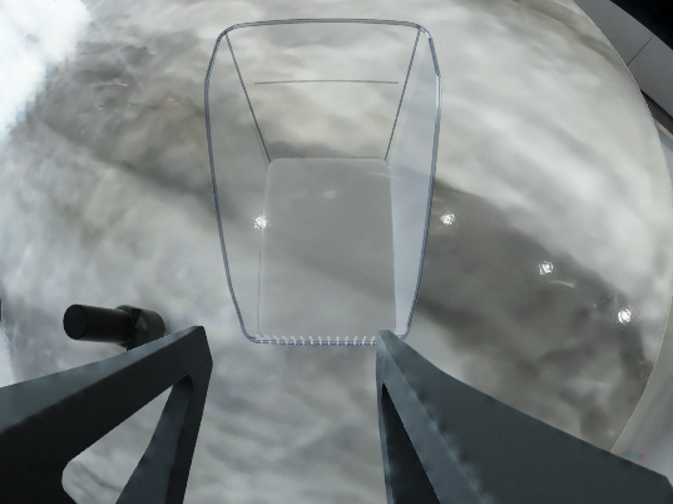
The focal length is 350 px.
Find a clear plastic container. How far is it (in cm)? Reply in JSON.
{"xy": [286, 136], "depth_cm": 21.1}
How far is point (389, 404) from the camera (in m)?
0.077
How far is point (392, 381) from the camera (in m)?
0.065
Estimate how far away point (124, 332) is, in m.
0.169
